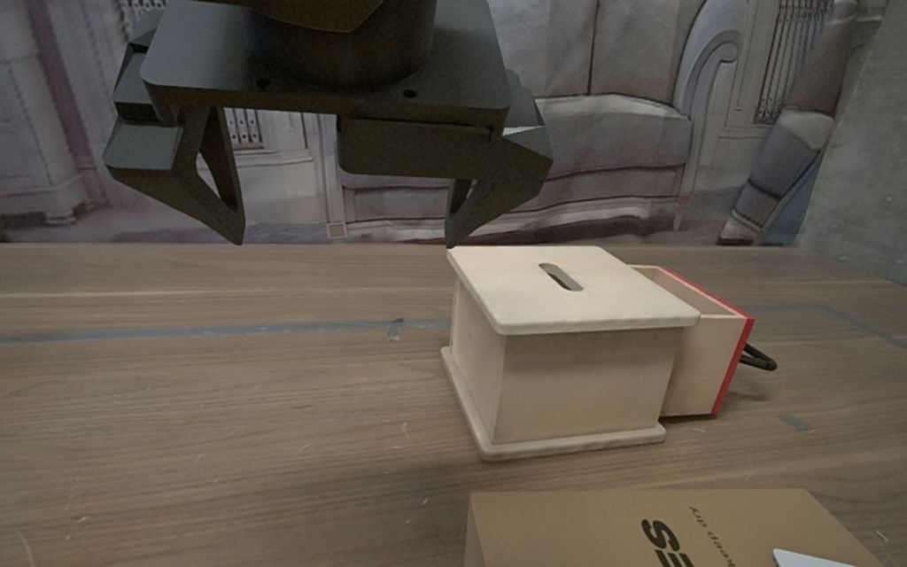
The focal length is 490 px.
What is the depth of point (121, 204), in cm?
68.0
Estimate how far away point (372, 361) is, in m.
0.461
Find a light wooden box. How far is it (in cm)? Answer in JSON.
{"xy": [517, 322], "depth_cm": 30.7}
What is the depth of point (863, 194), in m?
0.853
